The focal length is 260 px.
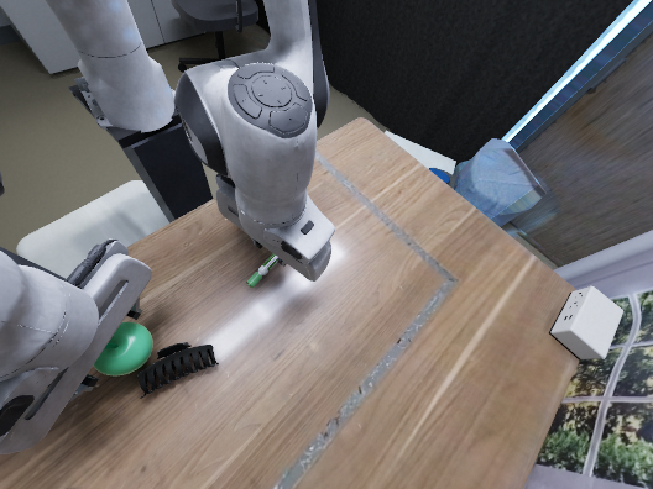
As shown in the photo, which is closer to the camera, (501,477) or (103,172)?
(501,477)

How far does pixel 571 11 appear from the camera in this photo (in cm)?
118.4

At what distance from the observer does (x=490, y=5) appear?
4.401 feet

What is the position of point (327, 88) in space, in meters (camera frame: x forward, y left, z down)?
(0.314, 0.002, -0.181)

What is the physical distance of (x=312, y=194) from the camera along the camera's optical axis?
23.20 inches

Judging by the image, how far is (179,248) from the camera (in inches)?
18.46

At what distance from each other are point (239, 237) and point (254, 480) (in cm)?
38.4

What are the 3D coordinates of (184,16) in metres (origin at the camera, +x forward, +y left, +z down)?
(1.526, 0.835, -1.316)

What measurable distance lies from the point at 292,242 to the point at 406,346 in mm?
305

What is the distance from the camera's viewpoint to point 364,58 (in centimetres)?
191.4

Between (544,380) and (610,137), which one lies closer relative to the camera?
(544,380)

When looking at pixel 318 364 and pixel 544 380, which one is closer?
pixel 318 364

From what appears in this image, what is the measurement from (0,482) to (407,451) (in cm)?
53.9

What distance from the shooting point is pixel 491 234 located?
639mm

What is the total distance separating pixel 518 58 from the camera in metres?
1.376

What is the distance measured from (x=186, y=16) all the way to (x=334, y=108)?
108.2cm

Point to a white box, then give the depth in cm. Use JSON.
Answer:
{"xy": [596, 329], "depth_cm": 51.5}

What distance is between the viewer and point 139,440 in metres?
0.331
